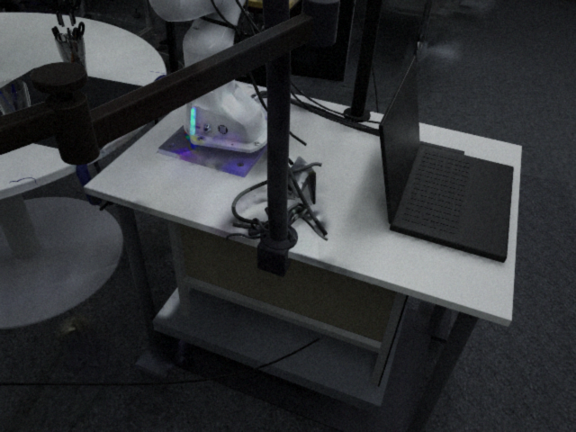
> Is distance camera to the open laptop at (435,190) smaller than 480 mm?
nope
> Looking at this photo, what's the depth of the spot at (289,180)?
1086 mm
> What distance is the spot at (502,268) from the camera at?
951 mm
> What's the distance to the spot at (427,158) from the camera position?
1186 mm
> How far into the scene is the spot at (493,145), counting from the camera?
1281 mm
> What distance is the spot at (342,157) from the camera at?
1210 mm
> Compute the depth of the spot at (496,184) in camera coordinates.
1122 mm
